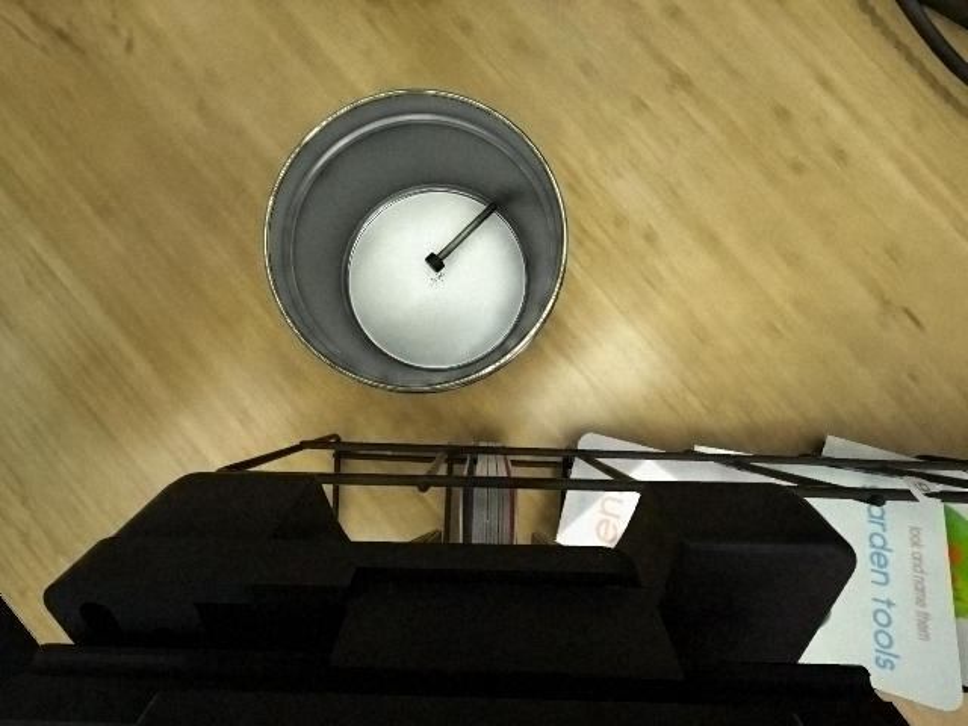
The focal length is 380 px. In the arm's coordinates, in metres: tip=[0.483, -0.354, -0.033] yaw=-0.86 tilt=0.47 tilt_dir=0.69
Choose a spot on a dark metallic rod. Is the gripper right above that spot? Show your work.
Dark metallic rod: pixel (434, 260)
Spot straight below the gripper: (487, 489)
Error right in the picture ≈ -0.028 m
Error up in the picture ≈ 0.123 m
Picture right, in the arm's axes = (cos(yaw), sin(yaw)) = (cos(-0.86), sin(-0.86)) = (0.652, -0.758)
Picture up, in the arm's axes = (-sin(yaw), cos(yaw)) = (0.758, 0.652)
Move = error right · picture right + error up · picture up = -0.028 · (0.652, -0.758) + 0.123 · (0.758, 0.652) = (0.075, 0.101) m
New position = tip + move = (0.483, -0.354) + (0.075, 0.101) = (0.558, -0.253) m
Distance to move = √(0.075² + 0.101²) = 0.126 m
Lined up (within 0.02 m)? 0.126 ≥ 0.02, so no
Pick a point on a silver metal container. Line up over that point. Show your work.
Silver metal container: pixel (372, 227)
Spot straight below the gripper: (487, 489)
Error right in the picture ≈ -0.062 m
Error up in the picture ≈ 0.144 m
Picture right, in the arm's axes = (cos(yaw), sin(yaw)) = (cos(-0.86), sin(-0.86)) = (0.652, -0.758)
Picture up, in the arm's axes = (-sin(yaw), cos(yaw)) = (0.758, 0.652)
Move = error right · picture right + error up · picture up = -0.062 · (0.652, -0.758) + 0.144 · (0.758, 0.652) = (0.069, 0.141) m
New position = tip + move = (0.483, -0.354) + (0.069, 0.141) = (0.552, -0.213) m
Distance to move = √(0.069² + 0.141²) = 0.157 m
Lined up before the move (within 0.02 m)? 0.157 ≥ 0.02, so no
